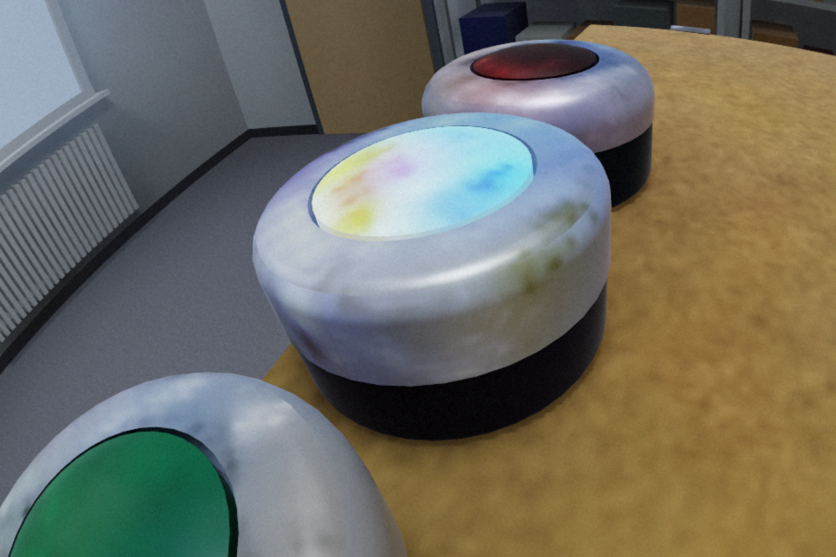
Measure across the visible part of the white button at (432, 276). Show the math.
Actual size: about 6.2 cm
Edge pixels: (257, 276), (607, 276)
Apparent size = 607 - 257 = 350 px
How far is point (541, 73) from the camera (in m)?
0.138
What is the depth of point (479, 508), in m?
0.096
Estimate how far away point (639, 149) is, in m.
0.147
